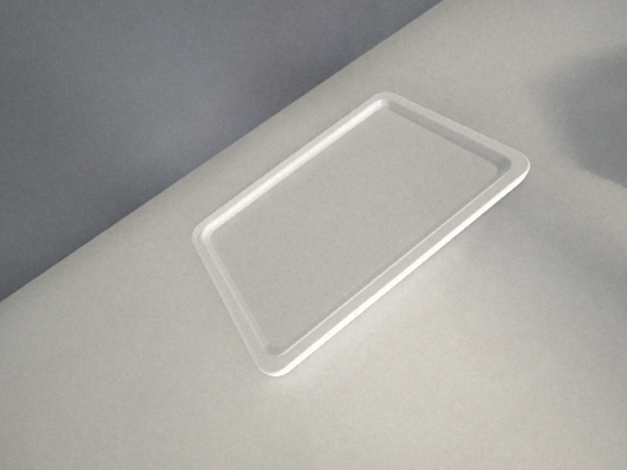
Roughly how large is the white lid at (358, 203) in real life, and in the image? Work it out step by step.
Real span ≈ 32.2 cm
Edge pixels: (228, 309), (457, 123)
Apparent span = √((457 - 228)² + (309 - 123)²) = 295 px
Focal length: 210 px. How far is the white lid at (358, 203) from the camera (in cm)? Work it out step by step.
Distance = focal length · real span / apparent span = 210 · 32.2 / 295 = 22.9 cm
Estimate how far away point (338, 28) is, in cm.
29.3
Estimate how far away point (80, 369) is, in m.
0.233
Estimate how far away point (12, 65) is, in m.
0.179
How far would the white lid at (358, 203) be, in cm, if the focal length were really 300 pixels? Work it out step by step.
Distance = focal length · real span / apparent span = 300 · 32.2 / 295 = 32.7 cm
